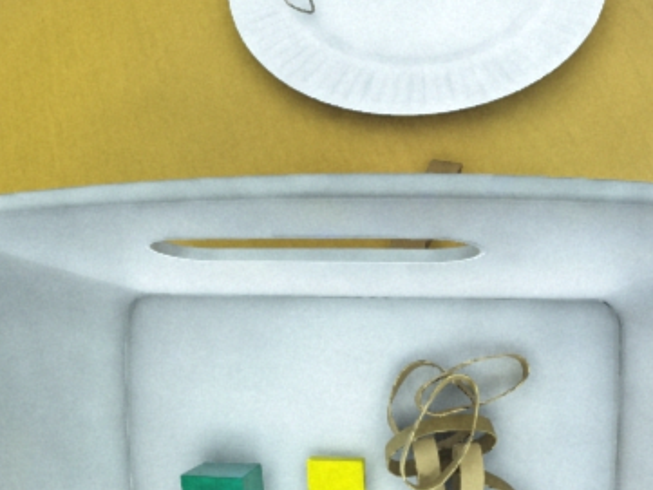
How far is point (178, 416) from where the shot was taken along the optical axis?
0.262 m

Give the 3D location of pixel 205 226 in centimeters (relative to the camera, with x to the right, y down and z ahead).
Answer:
(-3.0, -0.5, 12.8)

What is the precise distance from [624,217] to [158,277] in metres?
0.182

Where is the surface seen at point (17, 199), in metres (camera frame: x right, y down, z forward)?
(-0.078, -0.012, 0.115)

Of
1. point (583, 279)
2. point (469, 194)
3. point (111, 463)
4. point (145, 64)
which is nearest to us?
point (469, 194)

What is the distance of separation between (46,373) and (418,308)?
0.590 ft

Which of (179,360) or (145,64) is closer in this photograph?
(179,360)

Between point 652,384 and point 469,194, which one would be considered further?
point 652,384

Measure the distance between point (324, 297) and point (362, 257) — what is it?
0.318 feet

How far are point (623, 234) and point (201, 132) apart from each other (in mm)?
238

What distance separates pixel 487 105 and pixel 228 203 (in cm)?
19.6

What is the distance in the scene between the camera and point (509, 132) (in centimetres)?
25.5

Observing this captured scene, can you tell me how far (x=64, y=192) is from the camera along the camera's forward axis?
0.112 m

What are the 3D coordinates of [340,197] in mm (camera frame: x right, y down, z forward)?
(3, -9, 100)

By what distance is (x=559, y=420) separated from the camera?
223mm

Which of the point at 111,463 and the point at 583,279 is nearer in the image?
the point at 583,279

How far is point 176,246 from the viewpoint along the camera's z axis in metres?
0.168

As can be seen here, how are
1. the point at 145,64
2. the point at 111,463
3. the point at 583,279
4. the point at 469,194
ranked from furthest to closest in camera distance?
the point at 145,64 → the point at 111,463 → the point at 583,279 → the point at 469,194

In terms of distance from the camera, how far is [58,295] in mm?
222

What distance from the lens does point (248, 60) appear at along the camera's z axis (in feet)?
0.960

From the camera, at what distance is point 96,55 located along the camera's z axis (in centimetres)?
31.9

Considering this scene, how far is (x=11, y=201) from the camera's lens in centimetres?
11.6

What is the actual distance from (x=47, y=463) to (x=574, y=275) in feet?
0.782
